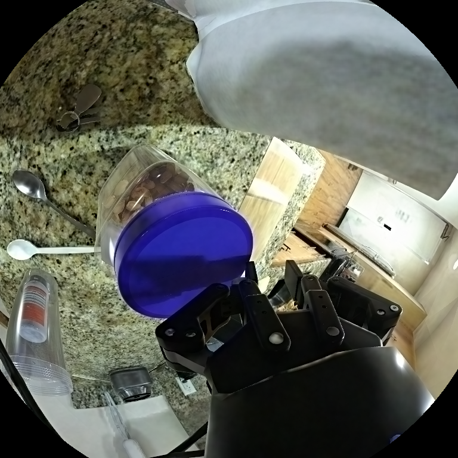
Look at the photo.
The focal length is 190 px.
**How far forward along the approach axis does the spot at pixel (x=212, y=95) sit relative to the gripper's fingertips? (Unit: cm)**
That'd be 5.9 cm.

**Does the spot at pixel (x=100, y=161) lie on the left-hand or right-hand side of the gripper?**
The spot at pixel (x=100, y=161)? left.

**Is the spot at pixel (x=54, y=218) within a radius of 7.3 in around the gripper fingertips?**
No.

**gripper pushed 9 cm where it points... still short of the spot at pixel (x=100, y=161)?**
No.

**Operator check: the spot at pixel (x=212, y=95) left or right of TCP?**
The answer is left.

